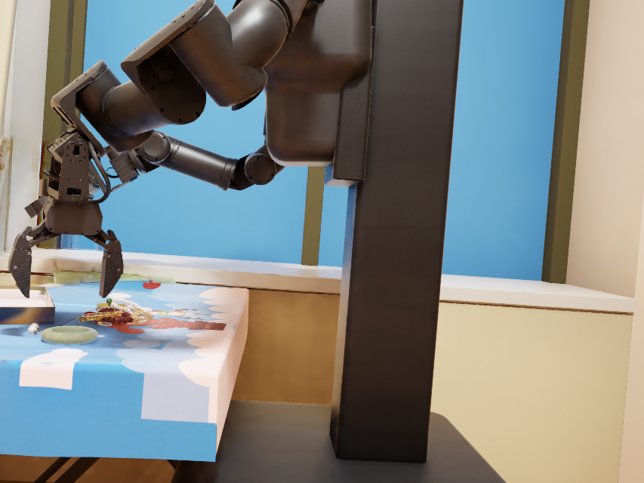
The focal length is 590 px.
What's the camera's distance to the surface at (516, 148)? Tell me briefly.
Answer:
Close to 2.19m.
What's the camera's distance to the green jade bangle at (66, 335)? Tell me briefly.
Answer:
Close to 0.88m.
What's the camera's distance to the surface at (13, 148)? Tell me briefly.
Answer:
Close to 1.79m.
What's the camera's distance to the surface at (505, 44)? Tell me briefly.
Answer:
Close to 2.17m.
